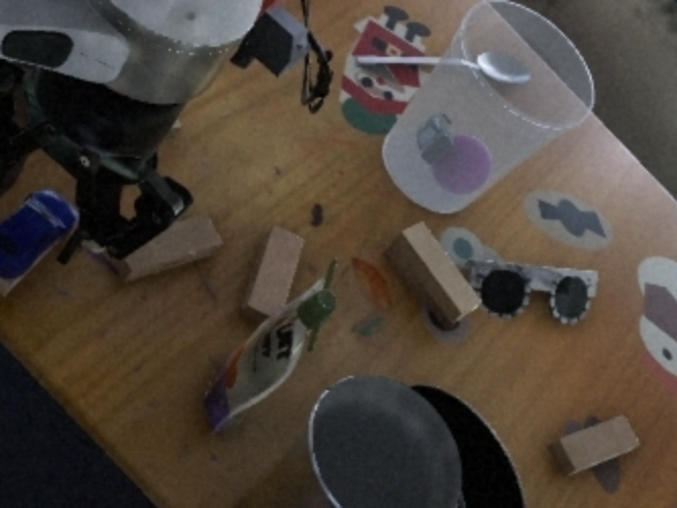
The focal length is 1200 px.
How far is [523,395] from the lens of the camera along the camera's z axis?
0.895 meters

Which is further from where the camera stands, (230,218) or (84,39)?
(230,218)

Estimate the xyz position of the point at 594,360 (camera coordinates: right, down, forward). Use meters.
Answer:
(0.202, 0.084, 0.952)

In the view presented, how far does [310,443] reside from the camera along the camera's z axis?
62.9 cm

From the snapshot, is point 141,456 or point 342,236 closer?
point 141,456

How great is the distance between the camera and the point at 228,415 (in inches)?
28.64

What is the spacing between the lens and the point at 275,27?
0.648 m

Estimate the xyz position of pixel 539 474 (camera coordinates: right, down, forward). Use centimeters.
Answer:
(14.4, 15.8, 86.2)

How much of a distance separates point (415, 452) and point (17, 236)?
0.874 ft

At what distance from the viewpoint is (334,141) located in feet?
3.077

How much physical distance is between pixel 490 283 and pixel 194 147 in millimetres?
250

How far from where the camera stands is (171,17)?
53.4cm

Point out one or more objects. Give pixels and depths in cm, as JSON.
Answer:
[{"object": "sunglasses", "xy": [570, 289], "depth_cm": 95.2}, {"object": "translucent plastic container", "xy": [539, 88], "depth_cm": 93.5}, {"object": "grey cup", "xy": [405, 480], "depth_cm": 70.1}, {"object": "wooden block", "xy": [612, 439], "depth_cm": 89.5}, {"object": "toy blue car", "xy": [11, 246], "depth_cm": 70.4}]

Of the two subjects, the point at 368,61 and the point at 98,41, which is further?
the point at 368,61

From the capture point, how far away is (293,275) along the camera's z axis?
0.827 metres

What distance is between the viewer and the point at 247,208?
0.858 m

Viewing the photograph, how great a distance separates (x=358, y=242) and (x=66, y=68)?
372 millimetres

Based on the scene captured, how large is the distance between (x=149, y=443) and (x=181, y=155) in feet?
0.744
